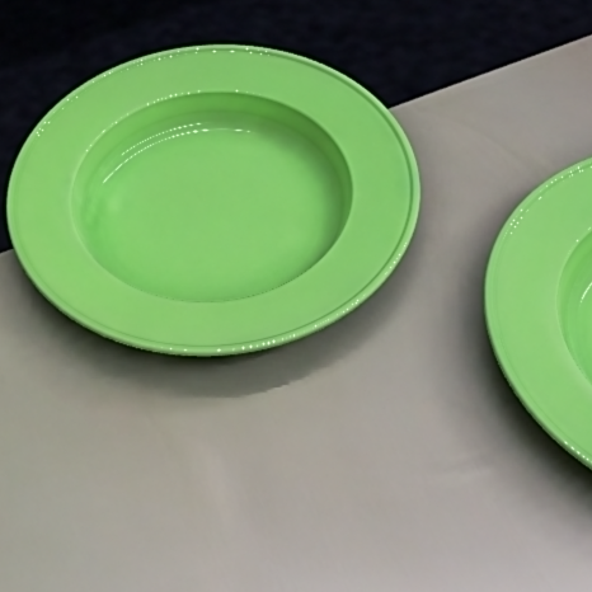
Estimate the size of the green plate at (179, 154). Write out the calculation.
Actual span ≈ 12.6 cm
Edge pixels: (6, 200), (420, 200)
Span in the image = 420 - 6 = 414 px
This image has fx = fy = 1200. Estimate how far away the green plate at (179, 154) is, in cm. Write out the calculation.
Distance = focal length · actual span / span in the image = 1200 · 12.6 / 414 = 36.5 cm
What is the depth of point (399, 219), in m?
0.356
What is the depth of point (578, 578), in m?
0.301
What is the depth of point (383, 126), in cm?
37.9
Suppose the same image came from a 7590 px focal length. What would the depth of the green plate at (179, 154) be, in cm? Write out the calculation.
Distance = focal length · actual span / span in the image = 7590 · 12.6 / 414 = 231.0 cm
